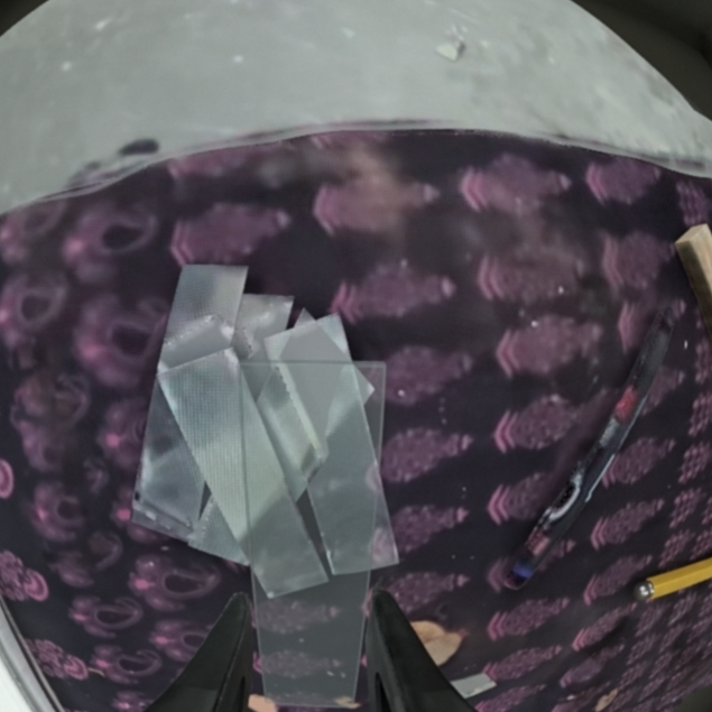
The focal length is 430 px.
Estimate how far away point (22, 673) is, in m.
0.189
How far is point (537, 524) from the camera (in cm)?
16.2
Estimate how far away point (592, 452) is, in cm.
15.0
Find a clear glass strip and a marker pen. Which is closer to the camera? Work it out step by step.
Clear glass strip: pixel (310, 548), depth: about 8.9 cm
Marker pen: pixel (615, 427), depth: about 14.3 cm
Comparison: 8.9 < 14.3
Answer: clear glass strip
